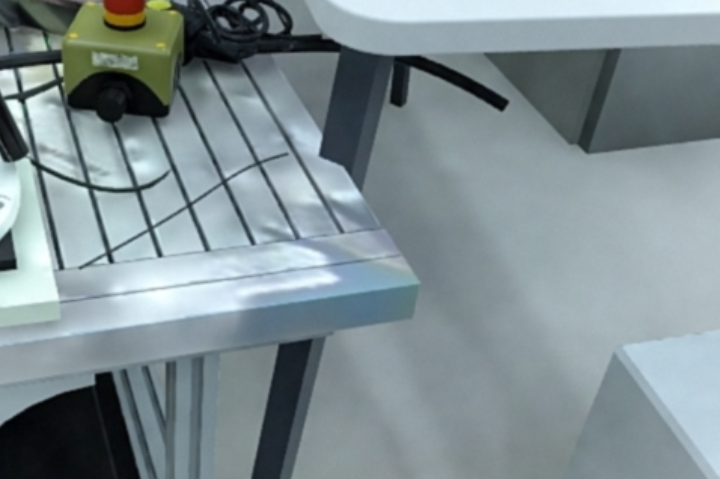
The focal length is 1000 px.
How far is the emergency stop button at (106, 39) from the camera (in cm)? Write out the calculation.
Physical span ≈ 9.0 cm
Edge pixels: (63, 39), (183, 39)
Apparent span = 183 − 63 = 120 px
Distance = focal length × physical span ÷ apparent span = 1000 × 9.0 ÷ 120 = 75.0 cm
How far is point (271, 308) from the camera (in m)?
0.588
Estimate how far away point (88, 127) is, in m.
0.724
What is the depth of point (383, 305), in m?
0.616
